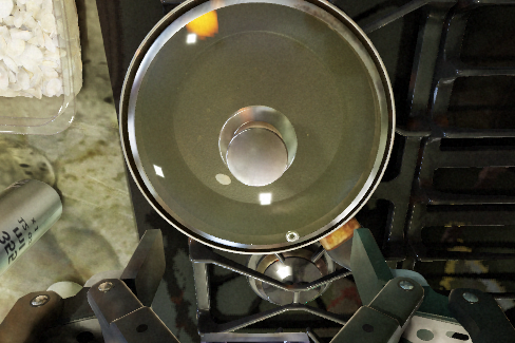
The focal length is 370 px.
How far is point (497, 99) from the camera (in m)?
0.36
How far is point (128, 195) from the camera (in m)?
0.41
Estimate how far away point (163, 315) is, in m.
0.48
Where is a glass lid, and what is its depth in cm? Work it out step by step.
Location: (234, 115)
Edge pixels: (127, 120), (388, 120)
Apparent size = 388 − 127 = 261 px
Physical size ≈ 18.7 cm
Depth = focal length × physical size ÷ apparent size = 370 × 18.7 ÷ 261 = 26.5 cm
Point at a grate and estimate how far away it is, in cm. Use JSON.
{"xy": [395, 190], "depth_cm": 37.2}
